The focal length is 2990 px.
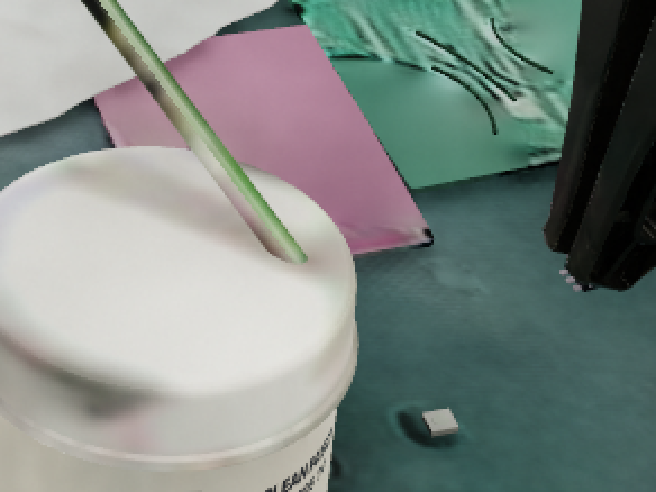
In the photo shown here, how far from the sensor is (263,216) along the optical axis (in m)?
0.498

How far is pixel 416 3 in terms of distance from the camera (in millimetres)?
681

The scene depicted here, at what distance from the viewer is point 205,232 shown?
1.647ft

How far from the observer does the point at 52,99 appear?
0.639 meters

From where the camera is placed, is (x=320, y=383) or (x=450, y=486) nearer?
(x=320, y=383)

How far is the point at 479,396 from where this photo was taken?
1.907 feet

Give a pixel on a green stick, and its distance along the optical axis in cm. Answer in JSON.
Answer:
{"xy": [192, 117], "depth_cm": 49.9}

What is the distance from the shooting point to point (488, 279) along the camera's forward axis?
23.99 inches

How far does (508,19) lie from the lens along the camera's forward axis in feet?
2.225

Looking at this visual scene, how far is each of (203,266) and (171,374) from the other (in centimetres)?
2.8

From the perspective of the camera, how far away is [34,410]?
0.482 meters

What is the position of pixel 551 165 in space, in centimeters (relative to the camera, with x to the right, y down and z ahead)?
(4.8, -1.7, 63.8)

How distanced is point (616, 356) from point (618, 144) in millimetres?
74

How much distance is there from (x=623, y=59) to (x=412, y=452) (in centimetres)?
8.8

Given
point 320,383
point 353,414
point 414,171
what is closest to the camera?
point 320,383

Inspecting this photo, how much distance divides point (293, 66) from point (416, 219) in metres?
0.058

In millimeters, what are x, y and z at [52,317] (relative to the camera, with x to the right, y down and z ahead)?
(-44, 12, 482)

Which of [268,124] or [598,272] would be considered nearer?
[598,272]
